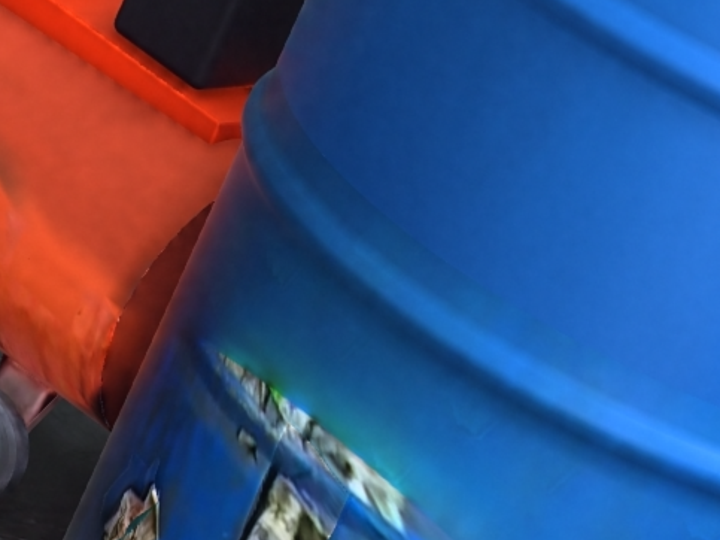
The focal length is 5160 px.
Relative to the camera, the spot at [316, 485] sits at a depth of 11.5 ft.
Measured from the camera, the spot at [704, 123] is 10.9 ft away.
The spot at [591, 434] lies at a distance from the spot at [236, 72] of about 2.1 ft.
